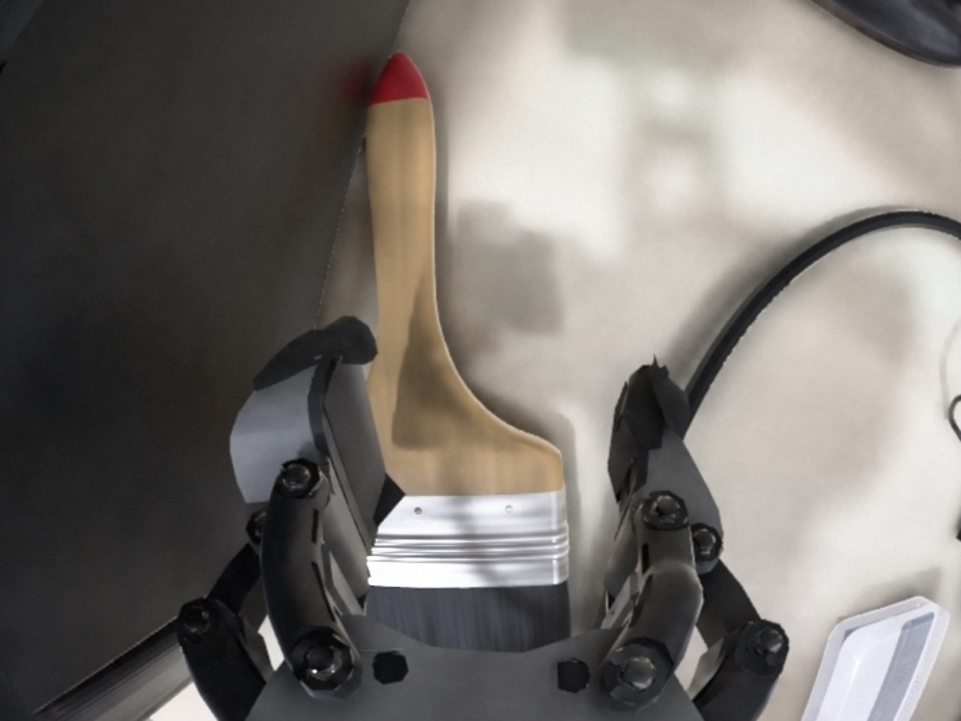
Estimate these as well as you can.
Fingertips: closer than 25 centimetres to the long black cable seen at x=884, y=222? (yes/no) yes
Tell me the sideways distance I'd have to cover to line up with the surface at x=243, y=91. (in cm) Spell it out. six centimetres left
